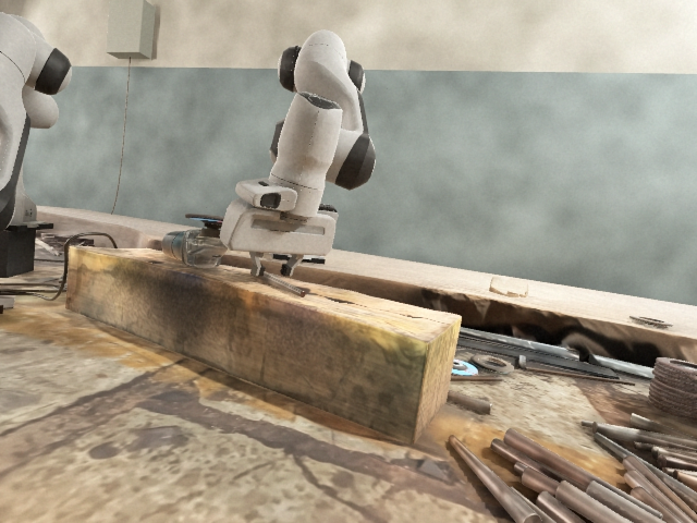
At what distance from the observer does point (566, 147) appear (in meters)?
1.779

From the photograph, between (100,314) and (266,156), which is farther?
(266,156)

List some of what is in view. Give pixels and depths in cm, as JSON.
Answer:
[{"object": "power cord", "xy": [66, 265], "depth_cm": 78.5}, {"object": "long wooden beam", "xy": [373, 360], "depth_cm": 49.6}, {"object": "metal rod", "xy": [266, 278], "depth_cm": 66.3}]

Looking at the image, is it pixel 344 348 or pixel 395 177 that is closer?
pixel 344 348

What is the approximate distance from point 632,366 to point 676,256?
115.5 cm

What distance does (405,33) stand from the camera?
1972mm

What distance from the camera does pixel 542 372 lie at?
809 mm

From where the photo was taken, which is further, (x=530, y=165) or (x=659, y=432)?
(x=530, y=165)

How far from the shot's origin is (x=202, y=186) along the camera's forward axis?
7.834 feet

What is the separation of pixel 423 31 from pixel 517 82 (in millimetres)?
545

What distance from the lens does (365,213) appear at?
2082mm

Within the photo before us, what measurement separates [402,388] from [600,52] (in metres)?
1.967

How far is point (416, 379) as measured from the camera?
18.52 inches

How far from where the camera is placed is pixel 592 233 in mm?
1764

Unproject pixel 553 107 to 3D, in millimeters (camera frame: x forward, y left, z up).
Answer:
(1787, -956, 718)

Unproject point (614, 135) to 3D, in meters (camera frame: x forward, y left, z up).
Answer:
(1.720, -1.194, 0.564)

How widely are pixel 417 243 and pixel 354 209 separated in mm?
391

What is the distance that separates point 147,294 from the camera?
0.697 metres
